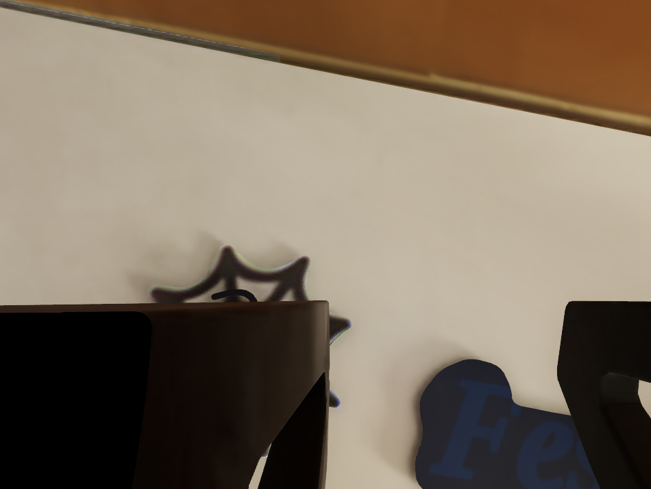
Question: How far from the camera would you say the point at (225, 454) is?
Answer: About 2.6 cm

Question: How far is the point at (307, 485) from where the picture was taken?
Answer: About 6.6 cm

Question: Can you tell how far the point at (325, 388) is from the camera?
Answer: About 7.7 cm

Question: The point at (643, 461) to the point at (309, 370), how far?
Answer: About 4.7 cm

Question: I'd like to know the distance between the point at (325, 388) and the point at (615, 439).
Answer: About 4.0 cm

Question: In this picture, how far from the camera is the point at (309, 370)?
Answer: About 5.6 cm

